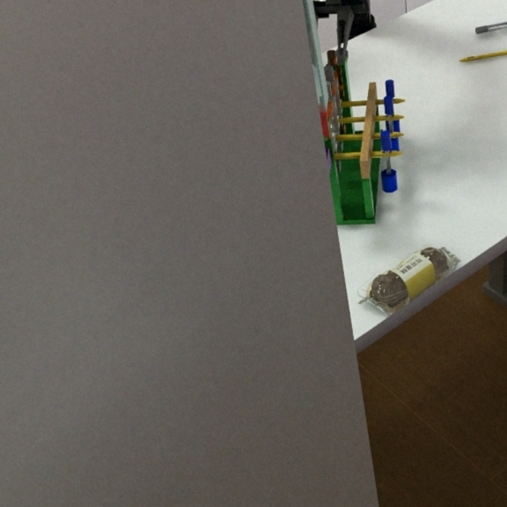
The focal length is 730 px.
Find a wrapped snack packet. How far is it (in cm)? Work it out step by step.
Pixel: (442, 262)
Edges: (398, 265), (418, 295)
Size in the image = √((418 - 398)² + (295 - 265)²) = 36 px
Real size ≈ 4.4 cm
Distance from the camera = focal length × real size / size in the image = 730 × 4.4 / 36 = 89.2 cm
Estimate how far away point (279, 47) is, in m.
0.560
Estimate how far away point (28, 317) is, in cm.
53.3
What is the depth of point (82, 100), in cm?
48.3
